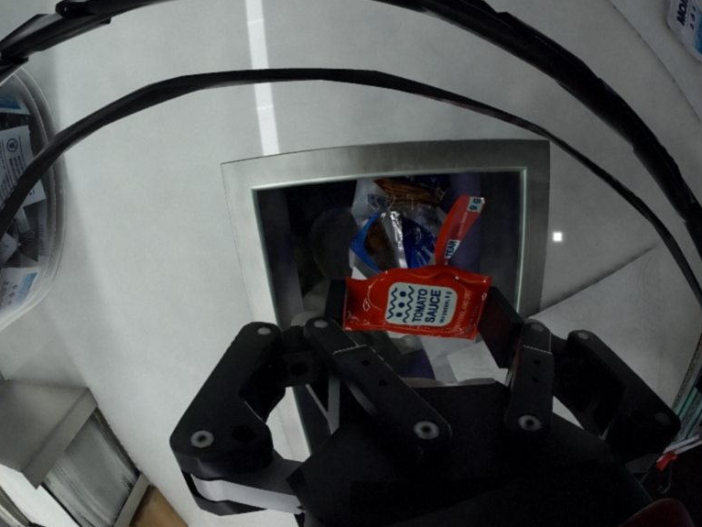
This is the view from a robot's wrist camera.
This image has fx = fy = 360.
What side-to-side motion aligns the claw with the blue white wipe sachet at column 672, row 27? Answer: 18.5 cm right
For the gripper to line up with the blue white wipe sachet at column 672, row 27, what vertical move in the tool frame is needed? Answer: 17.9 cm up
How far ahead along the tool axis is the blue white wipe sachet at column 672, row 27 from the TCP? Answer: 3.2 cm
